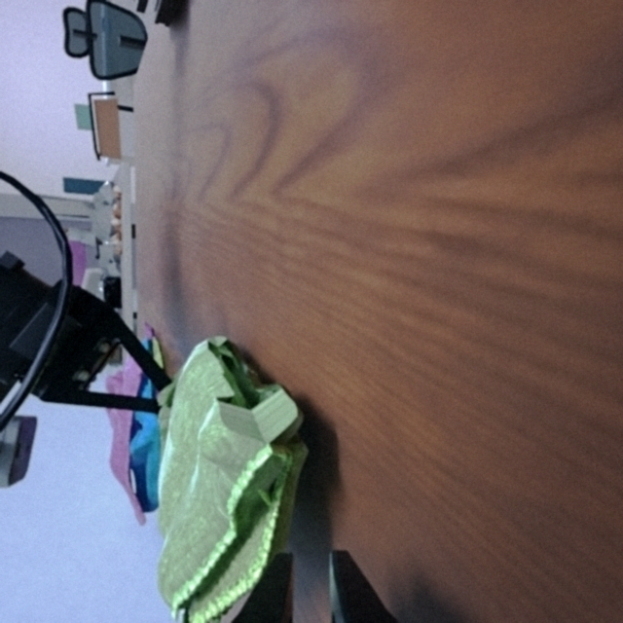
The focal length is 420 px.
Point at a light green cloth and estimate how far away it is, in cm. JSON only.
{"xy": [217, 498], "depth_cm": 17.2}
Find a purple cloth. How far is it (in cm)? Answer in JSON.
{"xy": [117, 460], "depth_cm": 62.0}
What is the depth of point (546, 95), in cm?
9.4
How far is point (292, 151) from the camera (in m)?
0.214
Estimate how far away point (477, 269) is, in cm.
11.3
